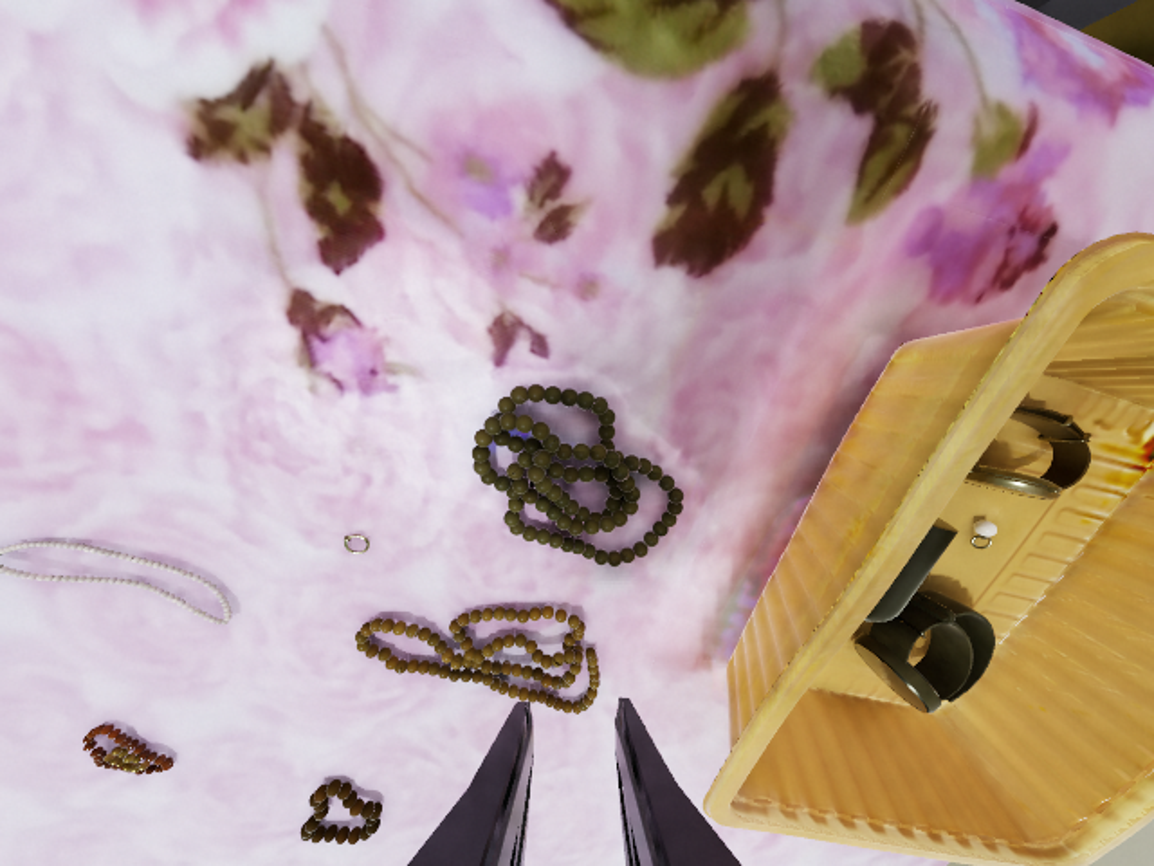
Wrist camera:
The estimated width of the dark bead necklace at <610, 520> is 7.0 cm.
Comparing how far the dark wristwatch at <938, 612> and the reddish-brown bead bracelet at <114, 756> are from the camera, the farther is the reddish-brown bead bracelet.
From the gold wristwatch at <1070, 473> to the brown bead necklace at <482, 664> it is 31.5 cm.
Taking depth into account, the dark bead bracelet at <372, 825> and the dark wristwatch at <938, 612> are 40.9 cm apart.
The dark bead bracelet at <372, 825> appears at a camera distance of 26.3 cm.
